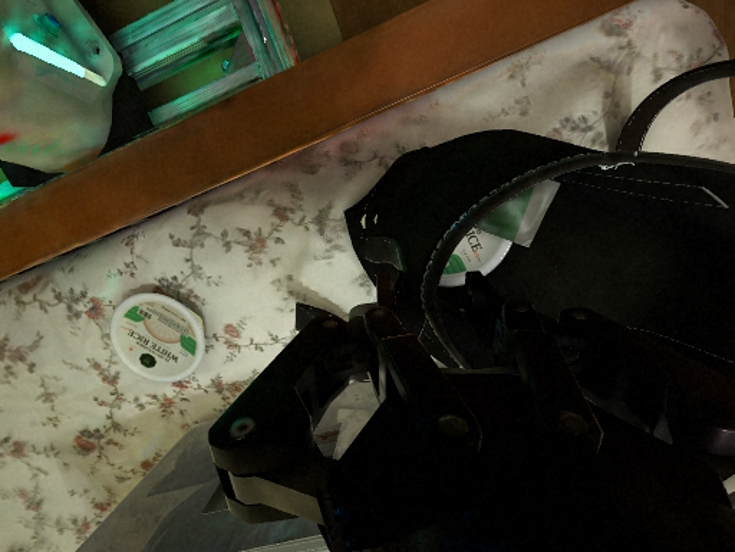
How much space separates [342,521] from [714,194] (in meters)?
0.261

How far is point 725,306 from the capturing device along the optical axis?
11.99 inches

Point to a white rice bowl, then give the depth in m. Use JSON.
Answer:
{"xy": [151, 351], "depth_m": 0.480}

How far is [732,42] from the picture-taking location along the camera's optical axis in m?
1.028

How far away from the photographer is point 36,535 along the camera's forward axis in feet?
2.042

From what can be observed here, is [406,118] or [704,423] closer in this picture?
[704,423]

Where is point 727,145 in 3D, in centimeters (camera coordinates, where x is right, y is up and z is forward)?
(43.2, 15.6, 39.9)

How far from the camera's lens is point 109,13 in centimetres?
35.5

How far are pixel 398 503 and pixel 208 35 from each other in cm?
41.1

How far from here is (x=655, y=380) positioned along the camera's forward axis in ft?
0.311

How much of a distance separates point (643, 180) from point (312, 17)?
1.119 feet

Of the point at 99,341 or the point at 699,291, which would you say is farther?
the point at 99,341

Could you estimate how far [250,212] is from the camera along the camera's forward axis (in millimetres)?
447

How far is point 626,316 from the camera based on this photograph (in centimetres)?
39.3

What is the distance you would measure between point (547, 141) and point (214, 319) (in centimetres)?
46.7

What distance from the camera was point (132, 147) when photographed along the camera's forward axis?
12.61 inches

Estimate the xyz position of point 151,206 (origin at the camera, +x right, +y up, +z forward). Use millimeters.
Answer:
(-219, 71, 337)

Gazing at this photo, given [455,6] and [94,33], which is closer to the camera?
[455,6]
